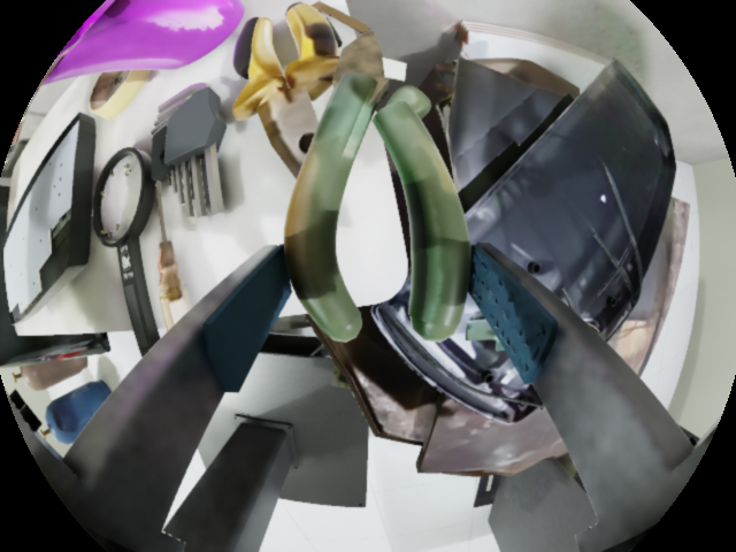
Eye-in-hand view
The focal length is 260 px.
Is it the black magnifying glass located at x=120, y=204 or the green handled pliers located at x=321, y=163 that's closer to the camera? green handled pliers
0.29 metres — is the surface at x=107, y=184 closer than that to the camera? Yep.
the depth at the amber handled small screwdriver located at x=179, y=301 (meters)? 0.140
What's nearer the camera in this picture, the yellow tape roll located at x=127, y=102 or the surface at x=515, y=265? surface at x=515, y=265
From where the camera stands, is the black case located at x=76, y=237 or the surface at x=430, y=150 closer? surface at x=430, y=150
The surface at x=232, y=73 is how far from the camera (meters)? 0.141
